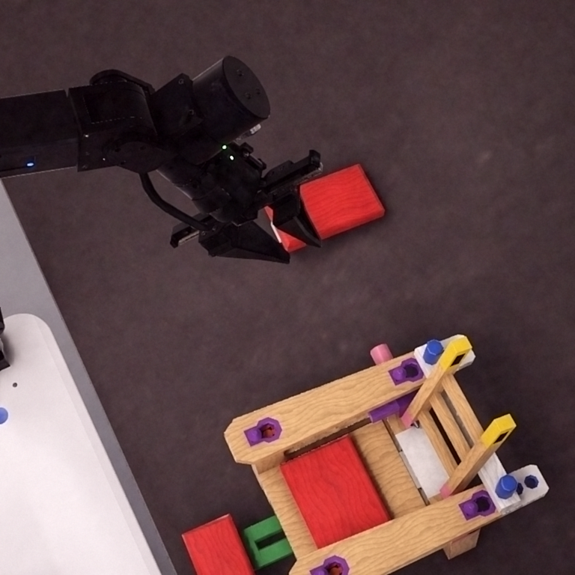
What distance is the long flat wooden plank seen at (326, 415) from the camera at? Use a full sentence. The long flat wooden plank seen at (326, 415) appears at a camera distance of 1.31 m.
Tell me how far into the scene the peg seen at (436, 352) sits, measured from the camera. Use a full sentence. The distance from the camera to the peg seen at (436, 352) is 1.30 m.
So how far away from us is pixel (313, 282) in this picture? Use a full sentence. From the viewpoint of this photo, pixel (313, 282) is 1.50 m away.
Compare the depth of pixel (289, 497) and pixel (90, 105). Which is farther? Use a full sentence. Out of pixel (289, 497) and pixel (90, 105), the one further from the camera is pixel (289, 497).
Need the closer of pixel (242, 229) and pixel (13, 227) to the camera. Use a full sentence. From the camera's viewpoint, the closer of pixel (242, 229) and pixel (13, 227) is pixel (242, 229).
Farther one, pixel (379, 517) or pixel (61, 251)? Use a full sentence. Given pixel (379, 517) and pixel (61, 251), the farther one from the lens is pixel (61, 251).
